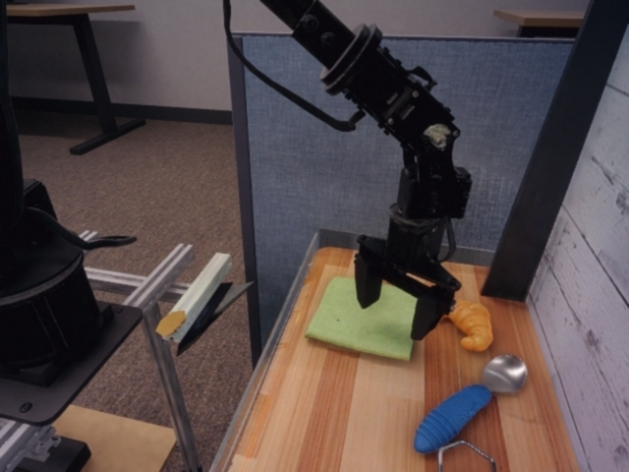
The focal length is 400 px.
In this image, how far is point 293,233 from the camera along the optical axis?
1.838 feet

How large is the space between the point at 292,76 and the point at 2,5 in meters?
0.285

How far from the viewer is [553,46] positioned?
39.9cm

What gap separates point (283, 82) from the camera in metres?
0.467

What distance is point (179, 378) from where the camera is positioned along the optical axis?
0.975m

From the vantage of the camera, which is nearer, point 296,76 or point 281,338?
point 281,338

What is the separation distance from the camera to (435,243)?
33.2cm

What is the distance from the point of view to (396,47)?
427 millimetres

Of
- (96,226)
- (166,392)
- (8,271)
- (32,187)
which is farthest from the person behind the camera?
(96,226)

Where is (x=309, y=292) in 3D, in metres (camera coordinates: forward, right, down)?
(0.443, -0.006, 0.063)

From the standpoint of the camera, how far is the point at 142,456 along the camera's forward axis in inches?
25.21

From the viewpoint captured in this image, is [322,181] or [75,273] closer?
[75,273]

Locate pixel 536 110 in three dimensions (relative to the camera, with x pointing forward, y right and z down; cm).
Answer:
(42.8, 23.9, -13.5)

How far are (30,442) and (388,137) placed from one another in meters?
0.446

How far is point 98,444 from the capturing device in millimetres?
657

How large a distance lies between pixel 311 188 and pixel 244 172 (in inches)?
3.61

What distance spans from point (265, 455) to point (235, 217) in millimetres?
1426
